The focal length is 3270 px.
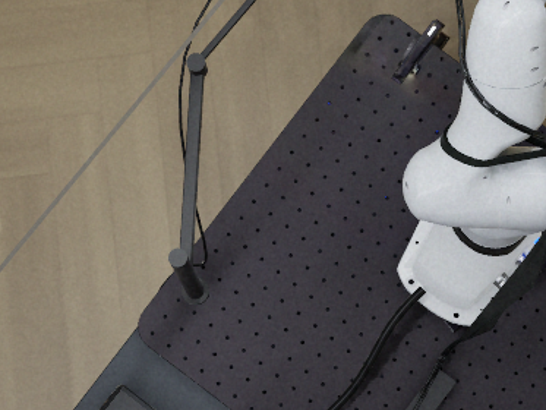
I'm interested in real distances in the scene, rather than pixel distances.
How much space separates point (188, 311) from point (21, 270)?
35.33 inches

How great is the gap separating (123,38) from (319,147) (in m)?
0.946

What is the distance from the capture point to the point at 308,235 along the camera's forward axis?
15.437 ft

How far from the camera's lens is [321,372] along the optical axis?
467.5 cm

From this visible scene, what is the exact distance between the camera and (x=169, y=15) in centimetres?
559.3

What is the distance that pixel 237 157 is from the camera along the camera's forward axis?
18.215ft

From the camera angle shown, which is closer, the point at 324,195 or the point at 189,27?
the point at 324,195

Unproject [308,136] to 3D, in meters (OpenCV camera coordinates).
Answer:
(0.051, -0.099, 4.727)

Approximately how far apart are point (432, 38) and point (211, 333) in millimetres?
530

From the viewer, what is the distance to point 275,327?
4687 millimetres

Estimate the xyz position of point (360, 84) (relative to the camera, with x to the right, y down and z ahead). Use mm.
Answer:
(127, -175, 4735)

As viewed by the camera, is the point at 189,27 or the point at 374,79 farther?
the point at 189,27

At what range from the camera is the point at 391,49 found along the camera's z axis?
474.1 centimetres

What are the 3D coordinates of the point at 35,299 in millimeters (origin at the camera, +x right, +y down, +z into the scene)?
(-402, 160, 5530)

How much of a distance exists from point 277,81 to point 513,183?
134.0cm

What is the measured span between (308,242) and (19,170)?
3.256 feet

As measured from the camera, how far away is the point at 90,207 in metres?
5.550

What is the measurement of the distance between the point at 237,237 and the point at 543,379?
1.589ft

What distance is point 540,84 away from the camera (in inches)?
165.00

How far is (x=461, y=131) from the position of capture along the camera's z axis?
425.1 cm
